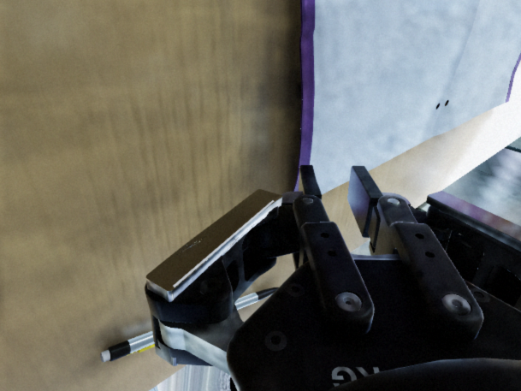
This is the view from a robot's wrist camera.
| fingertips → the spot at (380, 176) | 17.9cm. |
| the spot at (254, 184) left-right relation to gripper | Left. |
| end effector tip to the spot at (375, 32) distance | 12.5cm. |
